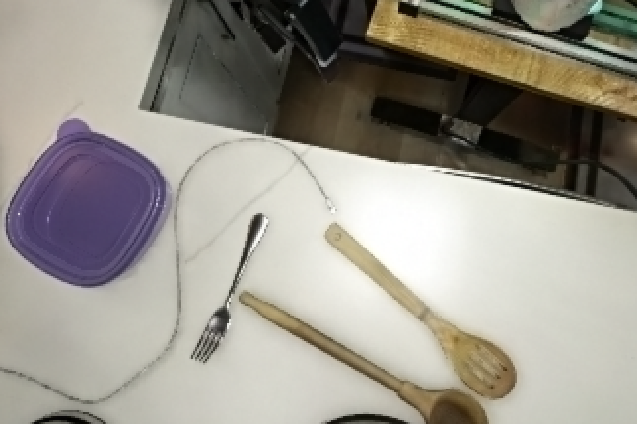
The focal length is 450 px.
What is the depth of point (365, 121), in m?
1.58
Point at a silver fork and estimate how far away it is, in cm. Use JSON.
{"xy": [215, 324], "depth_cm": 57.2}
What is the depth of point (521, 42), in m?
0.84
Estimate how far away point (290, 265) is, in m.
0.59
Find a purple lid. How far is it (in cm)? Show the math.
Pixel: (91, 174)
Edge pixels: (44, 271), (128, 146)
Size in the image = sqrt((128 - 44)**2 + (271 - 146)**2) = 151 px
Real size ~ 17.2 cm
Depth = focal length * real size / size in the image = 450 * 17.2 / 151 = 51.3 cm
